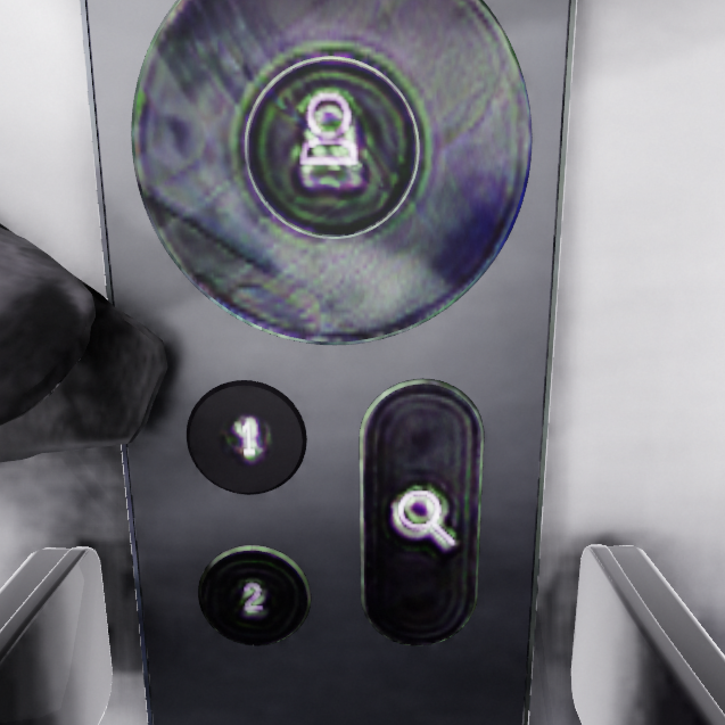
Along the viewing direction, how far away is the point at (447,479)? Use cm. Approximately 8.0 centimetres.
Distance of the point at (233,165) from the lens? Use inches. I'd say 2.8 inches.
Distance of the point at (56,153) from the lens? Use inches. Roughly 3.2 inches.
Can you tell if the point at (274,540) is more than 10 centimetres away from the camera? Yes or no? No
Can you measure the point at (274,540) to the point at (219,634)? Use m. Looks like 0.014 metres.
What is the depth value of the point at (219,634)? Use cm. 8.5 centimetres, roughly.
